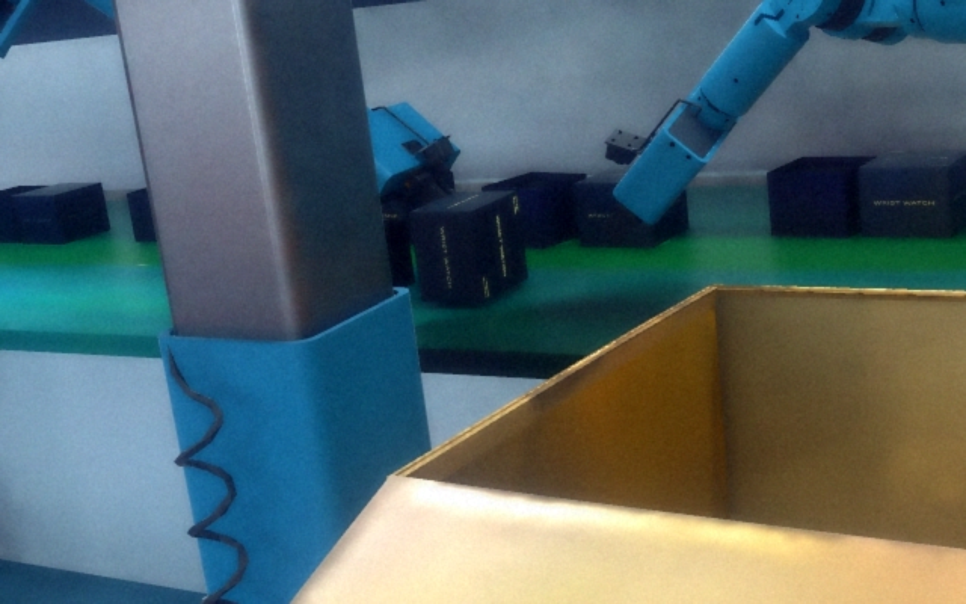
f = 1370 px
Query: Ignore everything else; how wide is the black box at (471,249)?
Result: 0.11 m.
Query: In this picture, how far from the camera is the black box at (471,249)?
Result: 1.32 m.
